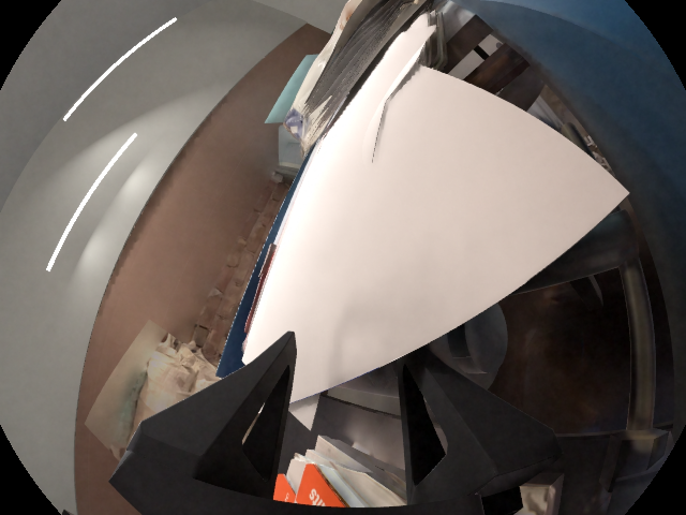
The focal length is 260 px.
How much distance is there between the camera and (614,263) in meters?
0.063

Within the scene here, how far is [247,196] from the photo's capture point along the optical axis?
6.102 ft

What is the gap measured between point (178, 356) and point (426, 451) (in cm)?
123.1

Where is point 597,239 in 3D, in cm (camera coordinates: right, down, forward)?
(9.8, -0.7, 6.7)

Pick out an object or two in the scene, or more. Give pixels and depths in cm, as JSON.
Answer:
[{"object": "white flat sheet", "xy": [418, 246], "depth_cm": 9.0}]

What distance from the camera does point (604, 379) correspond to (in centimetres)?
39.3

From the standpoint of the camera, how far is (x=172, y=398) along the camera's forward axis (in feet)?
2.662

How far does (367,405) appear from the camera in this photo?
126.1 centimetres

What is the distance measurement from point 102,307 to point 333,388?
1655mm

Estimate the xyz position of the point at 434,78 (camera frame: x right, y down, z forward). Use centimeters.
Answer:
(5.7, -11.1, 13.1)

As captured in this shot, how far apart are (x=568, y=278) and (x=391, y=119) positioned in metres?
0.156

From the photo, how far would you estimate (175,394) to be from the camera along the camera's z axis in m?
0.829

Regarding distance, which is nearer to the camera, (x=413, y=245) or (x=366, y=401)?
(x=413, y=245)

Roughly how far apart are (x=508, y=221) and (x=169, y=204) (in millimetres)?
1982

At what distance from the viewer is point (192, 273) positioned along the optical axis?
4.984ft

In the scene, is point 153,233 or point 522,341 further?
point 153,233

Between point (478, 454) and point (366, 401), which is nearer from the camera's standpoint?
point (478, 454)

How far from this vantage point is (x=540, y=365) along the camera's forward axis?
59.8cm
